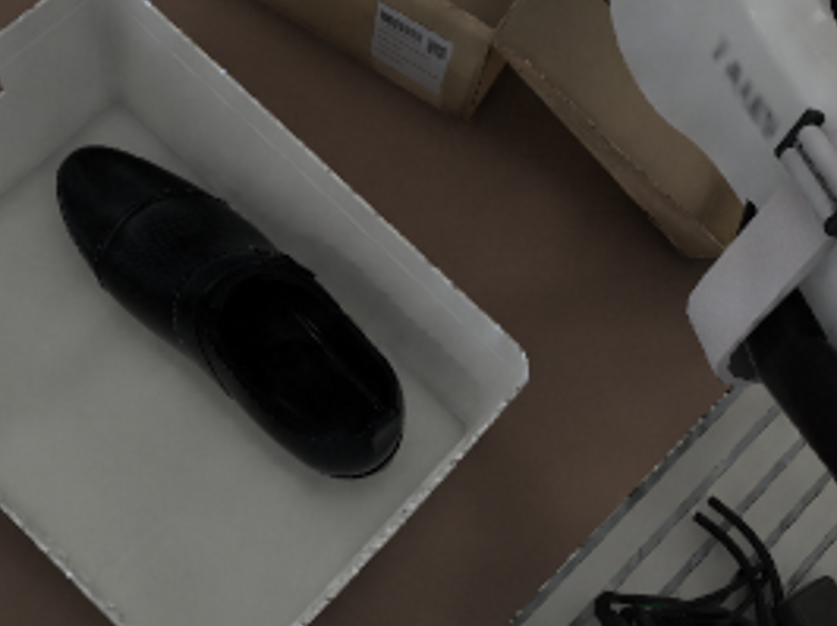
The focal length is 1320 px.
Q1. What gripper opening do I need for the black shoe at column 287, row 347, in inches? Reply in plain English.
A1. Side to side, the width of the black shoe at column 287, row 347 is about 3.2 inches.

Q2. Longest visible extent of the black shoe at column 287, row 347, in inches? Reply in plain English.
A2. Tip to tip, the black shoe at column 287, row 347 measures about 10.6 inches.

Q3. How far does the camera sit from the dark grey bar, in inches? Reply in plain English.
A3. Relative to the camera, the dark grey bar sits at a depth of 35.0 inches.

